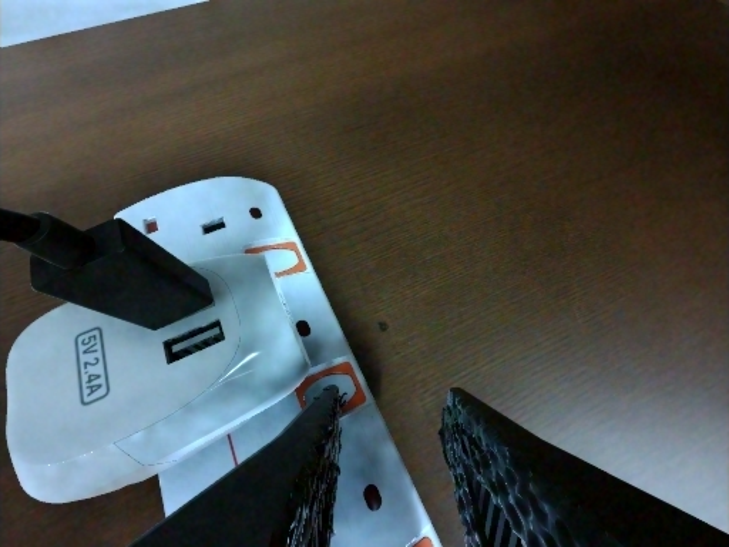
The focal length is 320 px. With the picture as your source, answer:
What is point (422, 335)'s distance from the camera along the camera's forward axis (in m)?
0.13

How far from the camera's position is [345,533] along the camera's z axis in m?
0.09

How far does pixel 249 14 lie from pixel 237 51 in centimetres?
4.6

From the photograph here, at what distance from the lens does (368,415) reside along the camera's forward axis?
103 mm

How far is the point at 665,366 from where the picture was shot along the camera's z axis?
0.13 metres

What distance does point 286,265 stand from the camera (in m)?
0.12

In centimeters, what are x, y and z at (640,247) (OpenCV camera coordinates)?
(13.1, -1.3, 15.3)

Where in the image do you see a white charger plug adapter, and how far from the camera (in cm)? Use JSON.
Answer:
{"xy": [200, 383], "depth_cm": 7.0}

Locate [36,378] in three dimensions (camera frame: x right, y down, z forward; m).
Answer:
(-0.072, 0.023, 0.070)

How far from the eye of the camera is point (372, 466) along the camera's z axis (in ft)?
0.31

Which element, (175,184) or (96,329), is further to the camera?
(175,184)

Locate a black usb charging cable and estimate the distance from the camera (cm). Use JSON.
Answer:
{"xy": [22, 230], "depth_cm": 4.3}

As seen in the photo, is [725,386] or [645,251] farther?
[645,251]

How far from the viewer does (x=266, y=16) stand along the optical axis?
23.8 cm

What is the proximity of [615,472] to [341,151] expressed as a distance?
183 mm

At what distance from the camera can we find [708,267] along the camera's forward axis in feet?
0.49

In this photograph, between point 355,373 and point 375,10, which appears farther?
point 375,10

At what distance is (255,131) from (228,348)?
0.502 feet

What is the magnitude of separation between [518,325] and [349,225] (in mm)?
88
